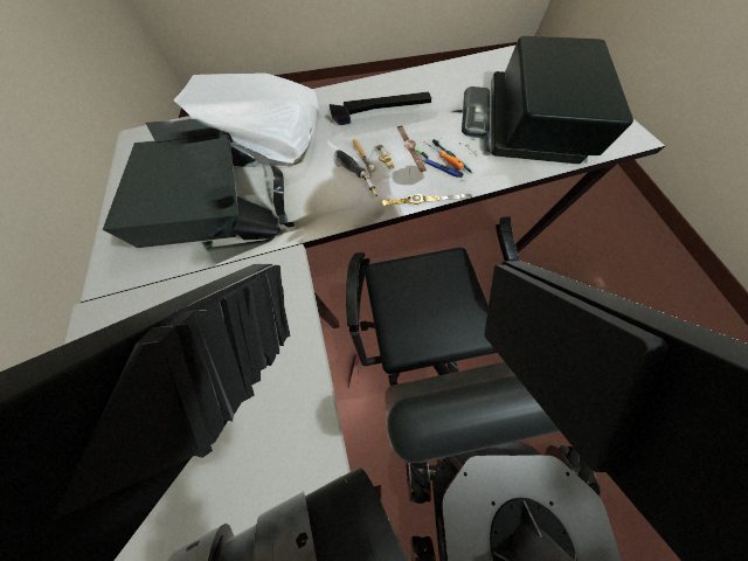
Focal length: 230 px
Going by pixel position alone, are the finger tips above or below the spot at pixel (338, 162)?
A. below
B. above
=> A
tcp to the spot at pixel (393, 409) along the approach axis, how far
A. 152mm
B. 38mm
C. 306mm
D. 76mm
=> A
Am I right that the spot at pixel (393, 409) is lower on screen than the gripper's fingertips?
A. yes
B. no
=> A
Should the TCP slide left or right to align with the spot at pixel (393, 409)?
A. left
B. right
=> B
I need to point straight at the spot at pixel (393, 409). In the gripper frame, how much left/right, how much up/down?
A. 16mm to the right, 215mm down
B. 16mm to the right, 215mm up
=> A
